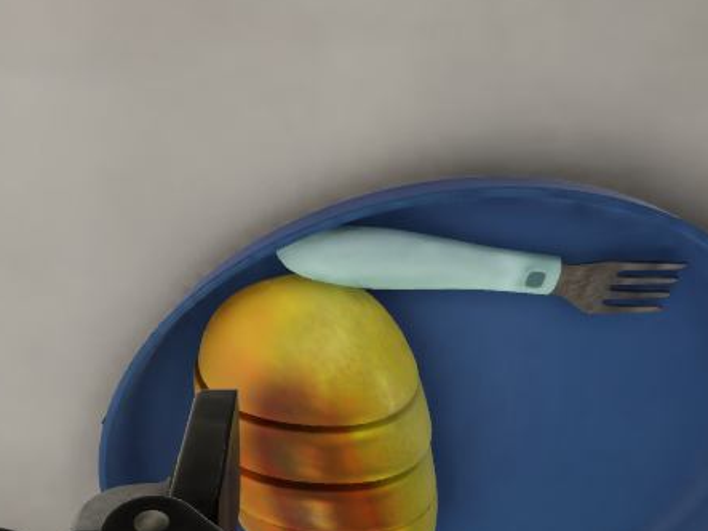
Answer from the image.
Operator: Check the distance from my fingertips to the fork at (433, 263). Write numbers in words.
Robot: One hundred sixteen millimetres
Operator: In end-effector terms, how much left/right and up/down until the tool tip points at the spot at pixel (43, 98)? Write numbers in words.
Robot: One hundred five millimetres left; forty-five millimetres up
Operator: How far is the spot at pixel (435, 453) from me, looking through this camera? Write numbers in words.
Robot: Three hundred forty-five millimetres
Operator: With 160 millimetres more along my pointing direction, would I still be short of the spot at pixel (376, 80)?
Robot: No
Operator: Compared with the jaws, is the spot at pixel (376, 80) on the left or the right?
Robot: Left
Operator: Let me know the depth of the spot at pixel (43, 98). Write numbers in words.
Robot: Two hundred fifty-three millimetres
